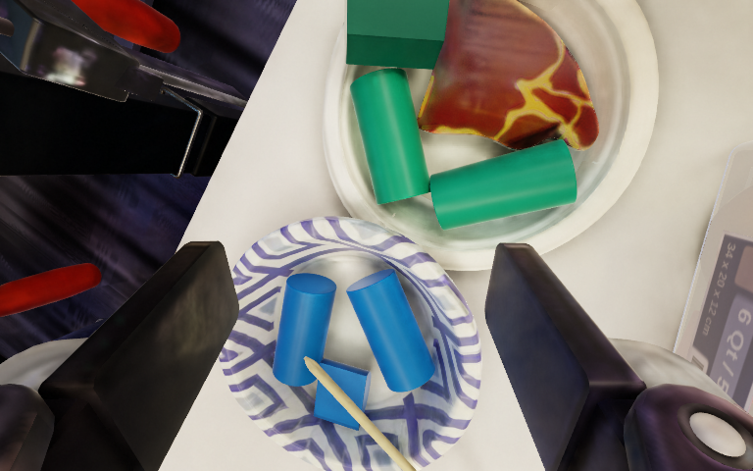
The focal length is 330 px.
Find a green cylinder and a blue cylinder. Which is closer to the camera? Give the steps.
Green cylinder: at (511, 184), depth ≈ 14.4 cm
Blue cylinder: at (315, 300), depth ≈ 18.1 cm
Compare the depths: 14.4 < 18.1
Answer: green cylinder
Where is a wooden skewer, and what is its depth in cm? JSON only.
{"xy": [395, 453], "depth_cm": 16.8}
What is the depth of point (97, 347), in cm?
4.3
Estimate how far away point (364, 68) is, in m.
0.171
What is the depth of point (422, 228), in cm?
17.7
